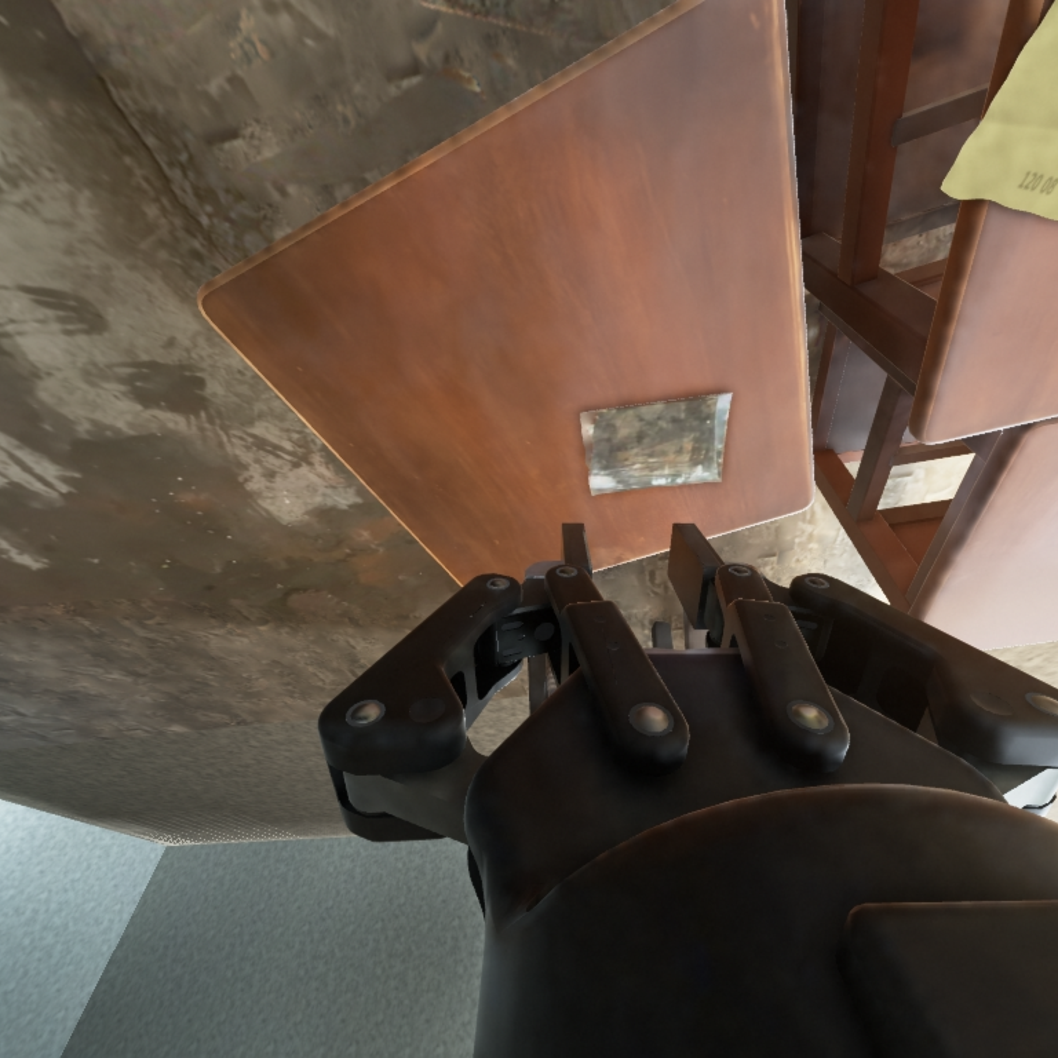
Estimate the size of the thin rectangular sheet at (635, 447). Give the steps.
Real span ~ 12.7 cm
Edge pixels: (585, 454), (725, 437)
Apparent span = sqrt((725 - 585)**2 + (454 - 437)**2) = 141 px
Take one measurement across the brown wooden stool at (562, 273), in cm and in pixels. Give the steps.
Real span ~ 39.9 cm
Edge pixels: (473, 124), (719, 535)
Apparent span = sqrt((719 - 473)**2 + (535 - 124)**2) = 479 px
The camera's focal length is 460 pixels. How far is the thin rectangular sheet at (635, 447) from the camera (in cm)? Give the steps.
Distance = focal length * real span / apparent span = 460 * 12.7 / 141 = 41.4 cm
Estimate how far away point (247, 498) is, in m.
1.096
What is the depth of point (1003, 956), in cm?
2.7
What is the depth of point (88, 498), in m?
1.100
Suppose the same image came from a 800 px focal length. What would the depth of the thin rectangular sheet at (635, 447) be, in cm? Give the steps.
Distance = focal length * real span / apparent span = 800 * 12.7 / 141 = 72.1 cm
